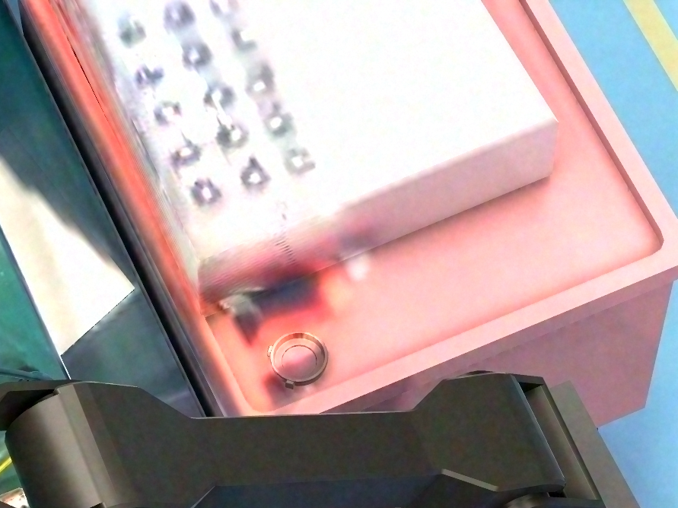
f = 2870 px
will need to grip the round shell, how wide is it Approx. 0.04 m
